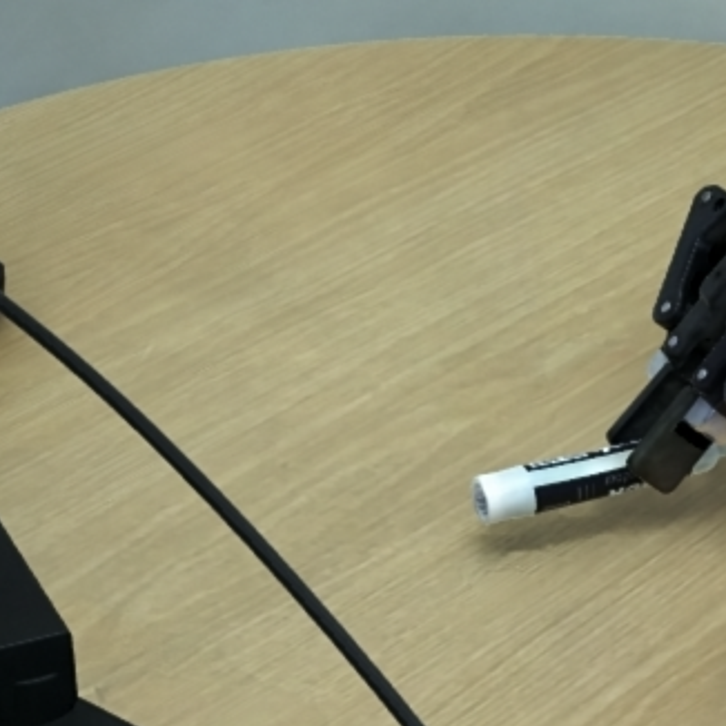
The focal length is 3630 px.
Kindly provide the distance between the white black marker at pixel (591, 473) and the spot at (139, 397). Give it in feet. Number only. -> 0.7
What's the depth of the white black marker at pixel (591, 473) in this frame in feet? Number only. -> 4.4
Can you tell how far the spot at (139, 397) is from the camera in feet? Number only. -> 4.8
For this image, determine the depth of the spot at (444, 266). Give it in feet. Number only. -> 5.1
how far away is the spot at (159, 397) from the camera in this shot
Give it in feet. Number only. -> 4.8
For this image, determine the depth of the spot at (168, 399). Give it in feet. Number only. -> 4.8
